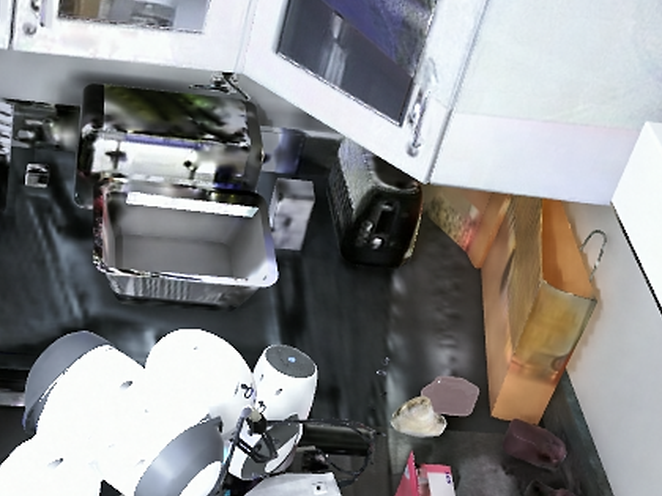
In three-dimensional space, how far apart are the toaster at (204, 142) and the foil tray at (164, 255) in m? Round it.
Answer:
Roughly 0.2 m in a straight line.
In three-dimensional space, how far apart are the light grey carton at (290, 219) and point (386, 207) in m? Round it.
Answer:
Roughly 0.2 m in a straight line.
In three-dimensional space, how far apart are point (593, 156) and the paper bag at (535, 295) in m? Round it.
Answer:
Roughly 0.3 m in a straight line.
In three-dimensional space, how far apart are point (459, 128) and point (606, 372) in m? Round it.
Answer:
Roughly 0.5 m in a straight line.
